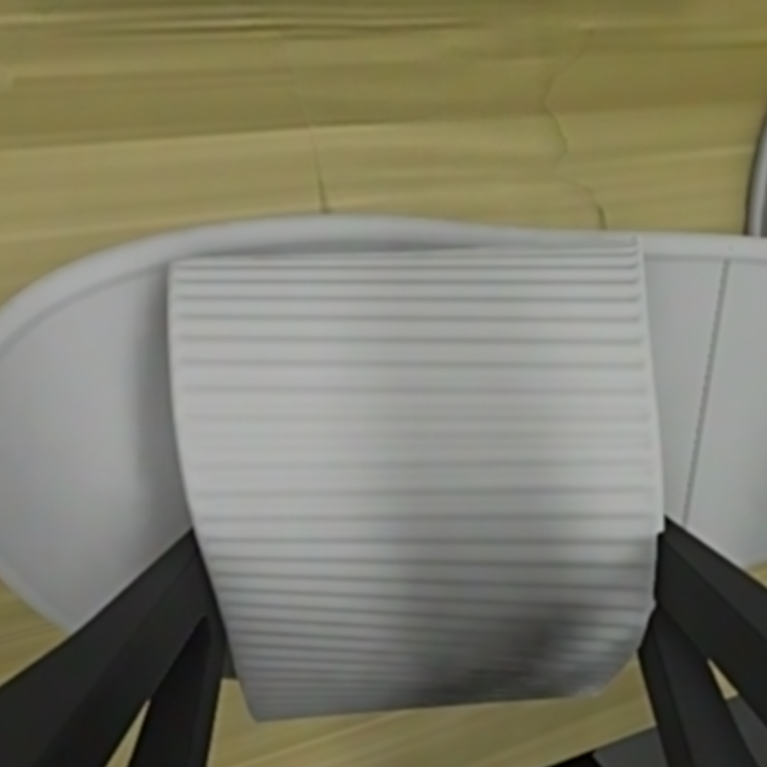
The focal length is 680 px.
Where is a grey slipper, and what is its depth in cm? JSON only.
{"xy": [349, 462], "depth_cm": 9.1}
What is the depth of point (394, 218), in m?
0.125
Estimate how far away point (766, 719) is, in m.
0.071
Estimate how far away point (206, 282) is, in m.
0.101
